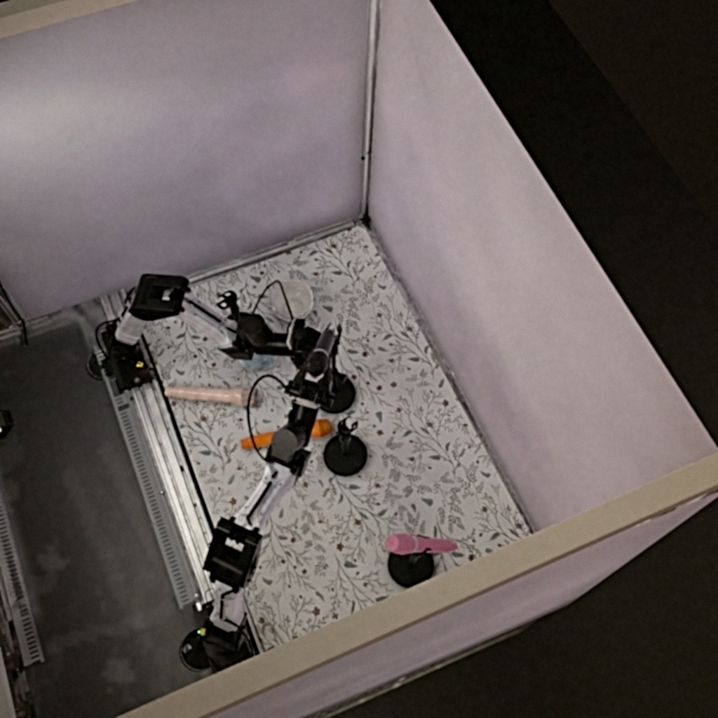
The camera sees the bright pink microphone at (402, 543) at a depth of 5.8 ft.
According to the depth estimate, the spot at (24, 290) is 7.2 ft from the camera.
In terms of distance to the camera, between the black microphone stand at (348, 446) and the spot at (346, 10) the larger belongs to the black microphone stand at (348, 446).
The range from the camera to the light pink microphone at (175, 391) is 7.2 ft.
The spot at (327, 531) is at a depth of 6.8 ft.
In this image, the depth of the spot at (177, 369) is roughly 7.4 ft.
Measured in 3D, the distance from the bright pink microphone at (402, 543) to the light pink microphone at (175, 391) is 2.5 ft.
